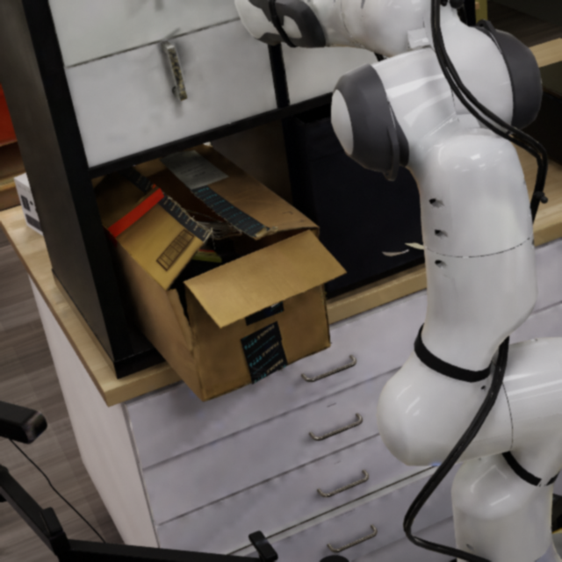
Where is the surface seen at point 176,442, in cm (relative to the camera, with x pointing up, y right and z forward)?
(-28.9, -18.8, 203.9)

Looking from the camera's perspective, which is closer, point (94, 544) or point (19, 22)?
point (94, 544)

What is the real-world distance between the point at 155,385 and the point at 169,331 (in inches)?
7.66

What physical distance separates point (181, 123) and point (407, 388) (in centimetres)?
78.5

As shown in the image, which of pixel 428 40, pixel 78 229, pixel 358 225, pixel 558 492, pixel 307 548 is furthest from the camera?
pixel 558 492

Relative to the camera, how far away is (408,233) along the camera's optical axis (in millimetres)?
2063

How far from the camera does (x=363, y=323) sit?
2107 millimetres

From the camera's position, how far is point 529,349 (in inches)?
47.35

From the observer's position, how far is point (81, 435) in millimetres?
2785

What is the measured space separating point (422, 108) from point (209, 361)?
771mm

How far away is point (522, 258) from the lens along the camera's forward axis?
111.3 cm

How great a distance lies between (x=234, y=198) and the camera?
1.908 meters

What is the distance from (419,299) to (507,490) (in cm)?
92.5

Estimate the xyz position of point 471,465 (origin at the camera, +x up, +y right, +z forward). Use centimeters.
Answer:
(-20.9, 21.5, 128.5)

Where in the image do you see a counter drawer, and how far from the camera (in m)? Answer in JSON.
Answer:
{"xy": [239, 462], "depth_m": 2.132}

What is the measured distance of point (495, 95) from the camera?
44.51 inches

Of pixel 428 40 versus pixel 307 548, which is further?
pixel 307 548

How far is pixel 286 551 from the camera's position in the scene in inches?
89.27
